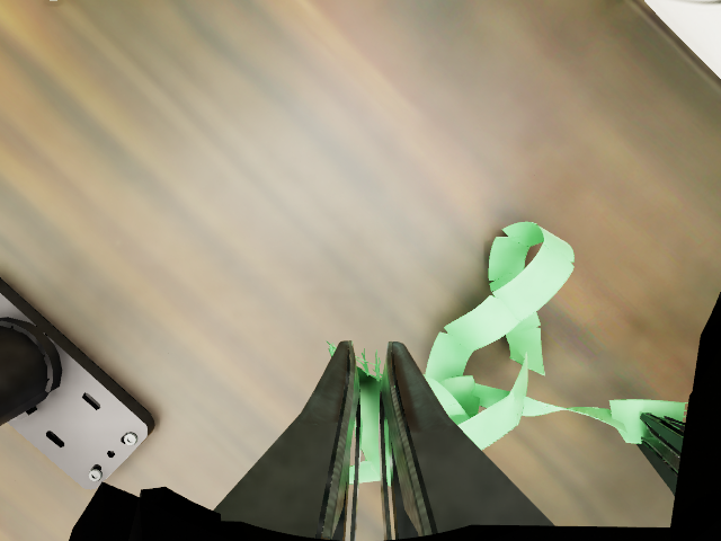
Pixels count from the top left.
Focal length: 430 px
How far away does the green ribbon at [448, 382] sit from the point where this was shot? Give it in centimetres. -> That's 25.6 cm.
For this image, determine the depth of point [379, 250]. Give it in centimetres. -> It's about 29.2 cm away.
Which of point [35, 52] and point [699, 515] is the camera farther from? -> That would be point [35, 52].
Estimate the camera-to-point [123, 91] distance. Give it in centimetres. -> Depth: 28.2 cm.
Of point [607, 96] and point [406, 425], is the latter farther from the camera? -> nope
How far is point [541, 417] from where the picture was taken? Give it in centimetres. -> The depth is 30.5 cm.
